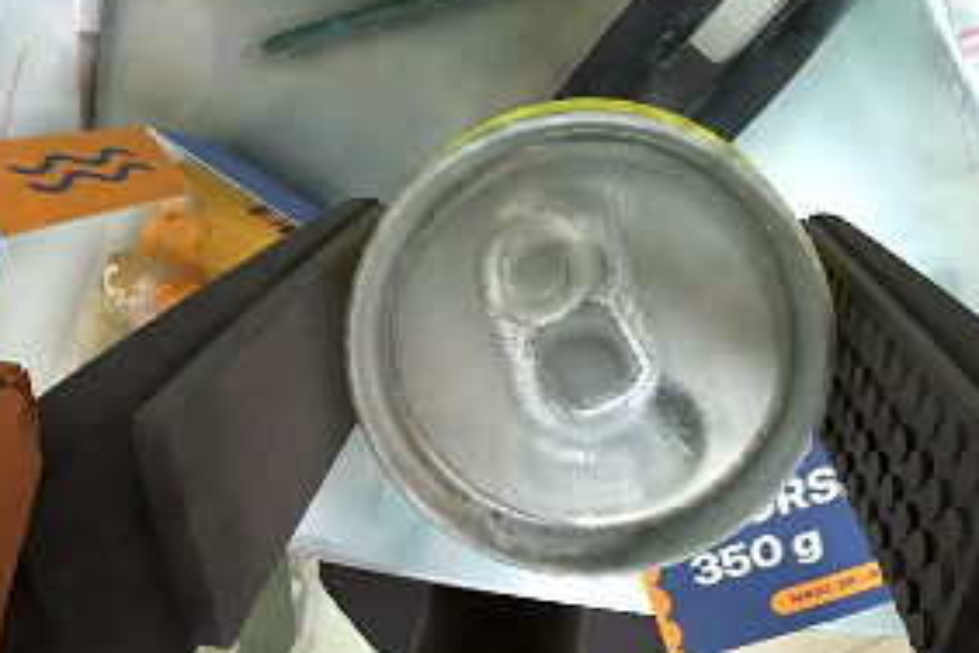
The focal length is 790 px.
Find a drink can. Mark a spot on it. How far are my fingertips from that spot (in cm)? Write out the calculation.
Where the fingertips would meet: pixel (592, 271), depth ≈ 10.9 cm
Drink can: pixel (647, 307), depth ≈ 8.0 cm
Forward = object depth − fingertip depth = 8.0 − 10.9 = -2.9 cm
Right of the fingertips ≈ 0.5 cm
Down from the fingertips ≈ 0.7 cm
Total distance = √(forward² + right² + down²) = √((-2.9)² + 0.5² + 0.7²) = 3.0 cm
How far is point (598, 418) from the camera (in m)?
0.084
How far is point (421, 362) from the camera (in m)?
0.083
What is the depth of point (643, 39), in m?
0.235
